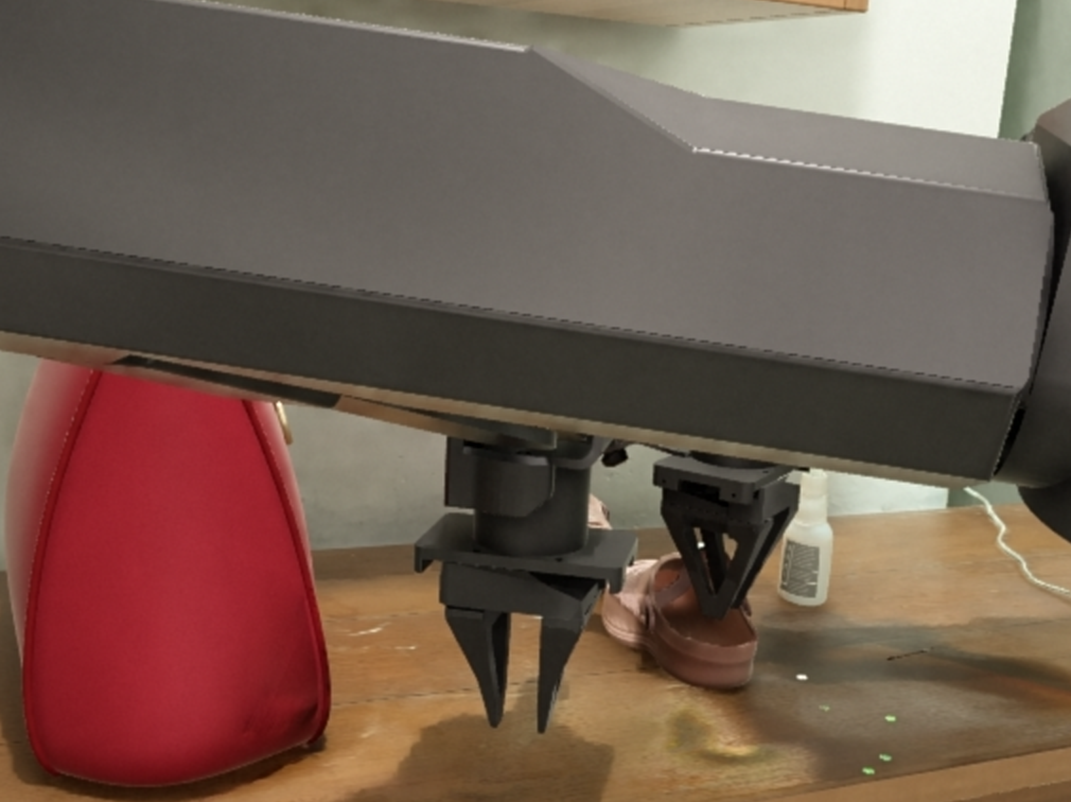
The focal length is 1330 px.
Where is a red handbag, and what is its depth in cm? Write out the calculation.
Location: (192, 572)
Opposite edges: (7, 583), (310, 546)
Span in pixels = sqrt((310 - 7)^2 + (583 - 546)^2) = 305 px
Actual span: about 15.0 cm
Distance = focal length * actual span / span in pixels = 1330 * 15.0 / 305 = 65.4 cm
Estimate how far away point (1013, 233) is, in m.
0.306
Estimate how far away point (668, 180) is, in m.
0.309
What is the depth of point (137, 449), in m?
0.644
